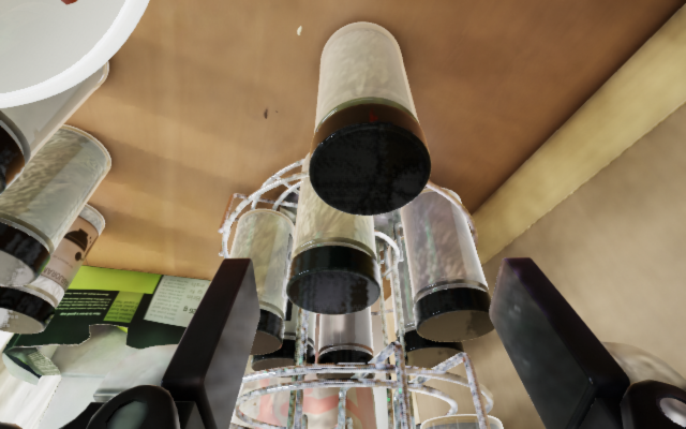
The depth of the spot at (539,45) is 0.177 meters.
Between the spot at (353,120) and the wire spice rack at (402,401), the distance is 0.090 meters.
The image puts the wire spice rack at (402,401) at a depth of 0.106 meters.
